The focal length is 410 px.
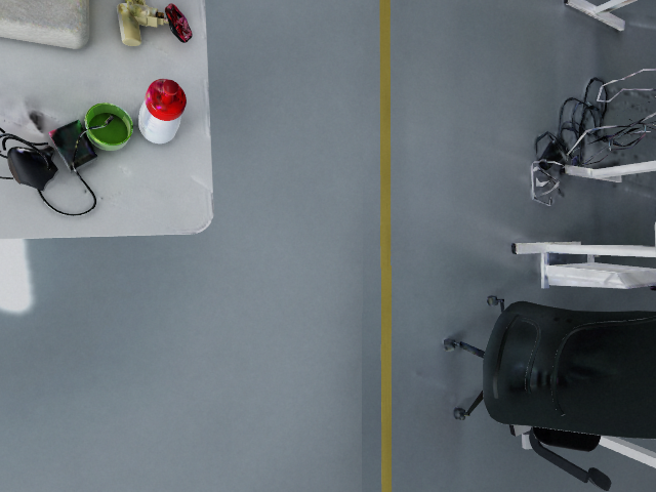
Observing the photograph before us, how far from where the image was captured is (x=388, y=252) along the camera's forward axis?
1.787m

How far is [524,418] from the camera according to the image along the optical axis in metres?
1.256

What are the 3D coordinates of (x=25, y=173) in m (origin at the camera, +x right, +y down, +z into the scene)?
(-0.404, -0.097, 0.539)

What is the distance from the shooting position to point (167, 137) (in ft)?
1.987

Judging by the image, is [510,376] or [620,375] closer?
[620,375]

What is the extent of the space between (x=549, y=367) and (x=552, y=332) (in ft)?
0.341

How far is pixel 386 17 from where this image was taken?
5.712ft

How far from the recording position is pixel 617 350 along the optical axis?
103.6 centimetres

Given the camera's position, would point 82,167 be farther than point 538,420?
No

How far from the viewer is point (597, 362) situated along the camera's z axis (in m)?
1.076

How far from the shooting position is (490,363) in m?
1.408

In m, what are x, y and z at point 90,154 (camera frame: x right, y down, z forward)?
(-0.332, -0.129, 0.567)

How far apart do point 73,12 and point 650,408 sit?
1.338 metres

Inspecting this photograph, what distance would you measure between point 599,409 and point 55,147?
1.304m

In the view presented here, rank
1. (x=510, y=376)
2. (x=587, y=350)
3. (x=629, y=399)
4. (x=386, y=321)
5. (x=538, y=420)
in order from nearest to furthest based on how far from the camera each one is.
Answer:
(x=629, y=399), (x=587, y=350), (x=538, y=420), (x=510, y=376), (x=386, y=321)

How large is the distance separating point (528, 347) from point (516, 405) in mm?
184

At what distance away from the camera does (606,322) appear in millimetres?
1089
